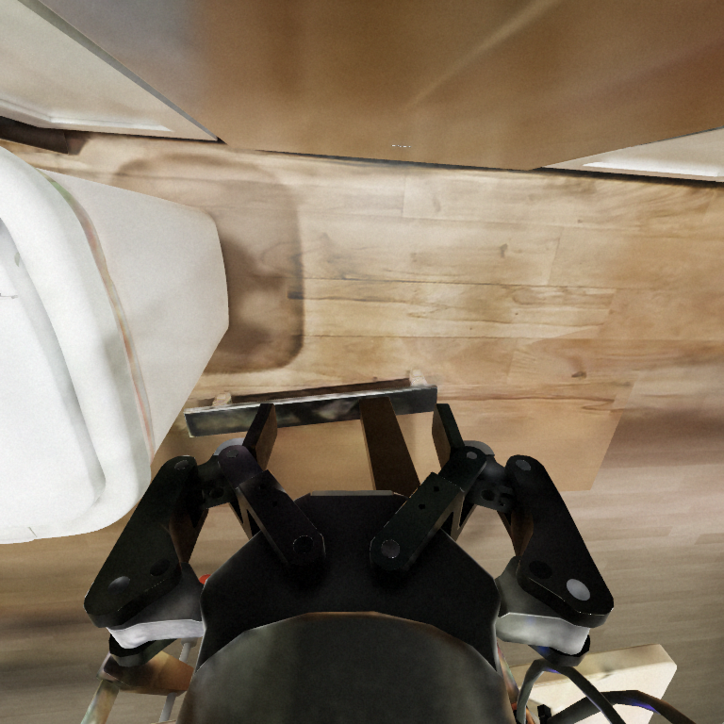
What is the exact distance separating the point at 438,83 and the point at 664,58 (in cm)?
15.7

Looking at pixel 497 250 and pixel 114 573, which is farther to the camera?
pixel 497 250

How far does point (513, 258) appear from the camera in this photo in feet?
2.922

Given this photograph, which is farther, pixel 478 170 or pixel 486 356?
pixel 486 356

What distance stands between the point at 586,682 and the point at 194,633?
0.164 metres

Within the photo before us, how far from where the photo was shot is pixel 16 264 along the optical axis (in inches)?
9.96

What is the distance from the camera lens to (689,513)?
1.398m

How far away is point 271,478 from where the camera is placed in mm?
122

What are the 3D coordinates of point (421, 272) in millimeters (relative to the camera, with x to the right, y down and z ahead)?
(154, -229, 879)

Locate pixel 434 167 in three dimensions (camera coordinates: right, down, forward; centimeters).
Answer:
(16.6, -44.7, 78.4)

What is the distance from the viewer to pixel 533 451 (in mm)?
1166

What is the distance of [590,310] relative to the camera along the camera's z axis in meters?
0.976

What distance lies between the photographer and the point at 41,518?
1.115 ft

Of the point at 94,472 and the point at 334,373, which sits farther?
the point at 334,373

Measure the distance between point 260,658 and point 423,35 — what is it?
0.313 meters

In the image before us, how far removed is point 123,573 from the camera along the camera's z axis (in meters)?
0.096

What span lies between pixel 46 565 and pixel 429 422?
4.401 feet
